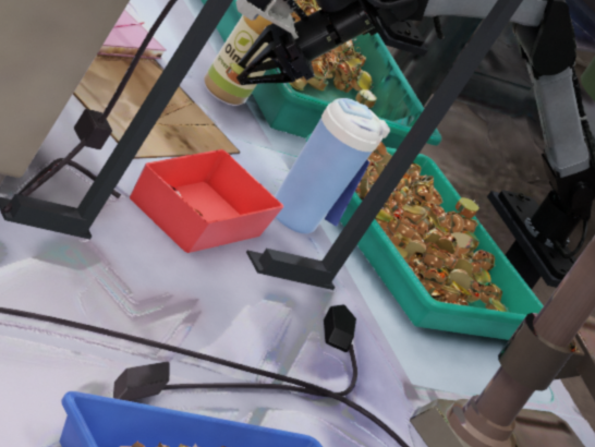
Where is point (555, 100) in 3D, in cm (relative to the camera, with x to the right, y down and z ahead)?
(37.0, -17.6, 448.6)

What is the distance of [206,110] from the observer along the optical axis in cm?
442.6

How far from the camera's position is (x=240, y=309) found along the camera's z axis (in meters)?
4.016

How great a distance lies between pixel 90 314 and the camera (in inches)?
149.79

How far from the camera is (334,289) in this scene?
4.196 m

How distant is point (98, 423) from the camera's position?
3.551 metres

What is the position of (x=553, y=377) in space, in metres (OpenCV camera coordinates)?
(0.323, 0.195, 3.955)

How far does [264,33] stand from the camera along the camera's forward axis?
4355 millimetres

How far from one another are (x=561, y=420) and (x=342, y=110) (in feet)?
1.665

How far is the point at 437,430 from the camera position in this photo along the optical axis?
399.8 centimetres

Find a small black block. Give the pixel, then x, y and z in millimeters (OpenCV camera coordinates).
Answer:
(334, 318), at (48, 125, 4101)

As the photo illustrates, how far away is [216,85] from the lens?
175.85 inches

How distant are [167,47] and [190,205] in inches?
21.47

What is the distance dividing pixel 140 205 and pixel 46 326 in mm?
391

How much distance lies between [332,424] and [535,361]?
10.51 inches

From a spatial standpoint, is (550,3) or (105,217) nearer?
(105,217)

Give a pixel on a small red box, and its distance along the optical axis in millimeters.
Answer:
[213,182], 4231 millimeters

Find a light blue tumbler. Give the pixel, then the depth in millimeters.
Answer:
[332,171], 4216 millimeters

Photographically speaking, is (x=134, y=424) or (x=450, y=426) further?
(x=450, y=426)

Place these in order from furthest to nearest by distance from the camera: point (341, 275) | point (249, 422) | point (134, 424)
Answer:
1. point (341, 275)
2. point (249, 422)
3. point (134, 424)
